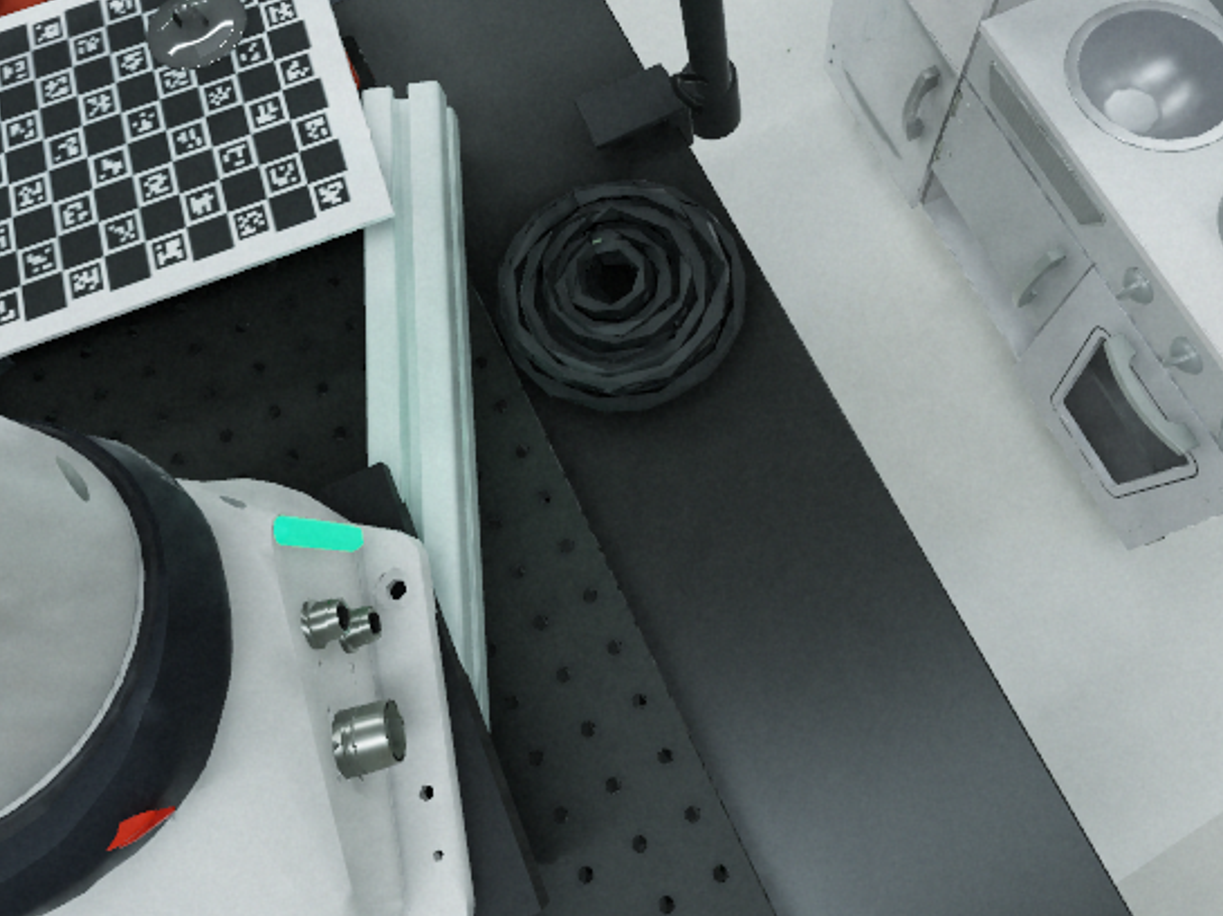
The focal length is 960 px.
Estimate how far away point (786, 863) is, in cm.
41.2
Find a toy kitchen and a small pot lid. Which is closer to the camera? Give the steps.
Toy kitchen: pixel (1091, 342), depth ≈ 98.0 cm
Small pot lid: pixel (221, 19), depth ≈ 49.9 cm
Compare the depths: 49.9 < 98.0
Closer: small pot lid
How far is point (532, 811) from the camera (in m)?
0.411
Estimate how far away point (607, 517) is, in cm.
46.3
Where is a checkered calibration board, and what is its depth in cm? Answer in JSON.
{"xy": [30, 225], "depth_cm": 46.2}
